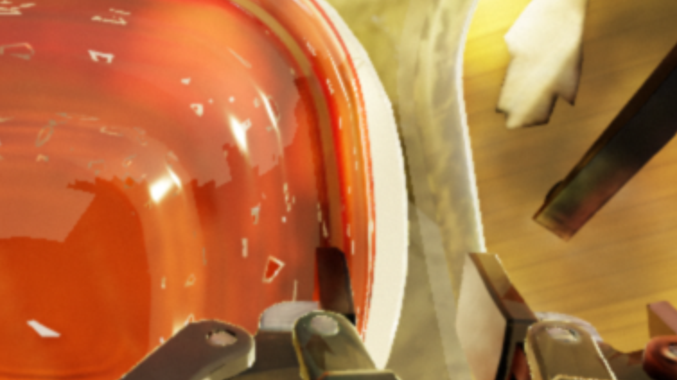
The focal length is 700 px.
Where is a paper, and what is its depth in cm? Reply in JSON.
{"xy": [523, 97], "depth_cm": 110.6}
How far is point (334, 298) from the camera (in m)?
0.138
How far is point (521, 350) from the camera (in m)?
0.127
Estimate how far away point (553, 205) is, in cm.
107.1
